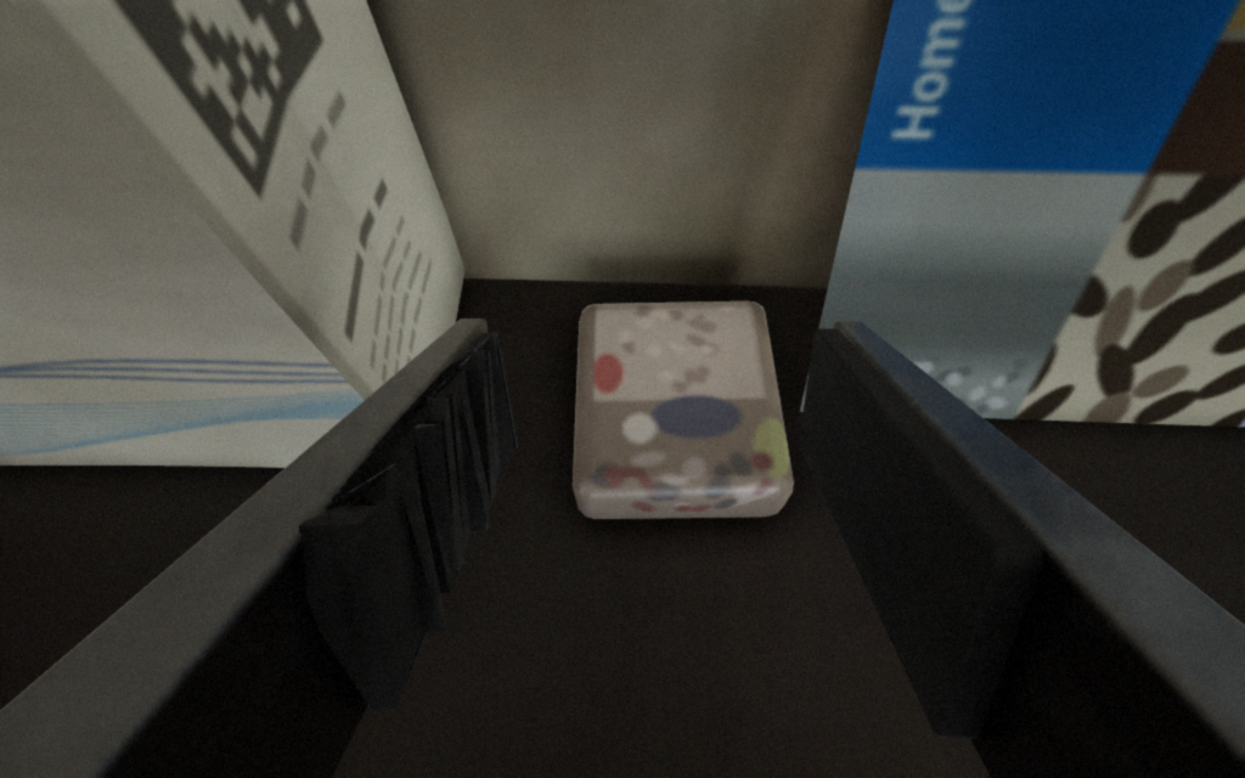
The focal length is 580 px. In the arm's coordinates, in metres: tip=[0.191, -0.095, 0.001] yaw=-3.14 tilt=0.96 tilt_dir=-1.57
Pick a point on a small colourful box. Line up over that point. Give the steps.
Small colourful box: at (647, 394)
Spot straight below the gripper: (648, 537)
Error right in the picture ≈ -0.001 m
Error up in the picture ≈ 0.031 m
Picture right, in the arm's axes = (cos(yaw), sin(yaw)) = (cos(-3.14), sin(-3.14)) = (-1.000, -0.002)
Picture up, in the arm's axes = (-sin(yaw), cos(yaw)) = (0.002, -1.000)
Move = error right × picture right + error up × picture up = -0.001 × (-1.000, -0.002) + 0.031 × (0.002, -1.000) = (0.001, -0.031) m
Goal = tip + move = (0.191, -0.095) + (0.001, -0.031) = (0.192, -0.126) m
Distance to move = √(0.001² + (-0.031)²) = 0.031 m
Lined up before moving (within 0.02 m)? 0.031 ≥ 0.02, so no
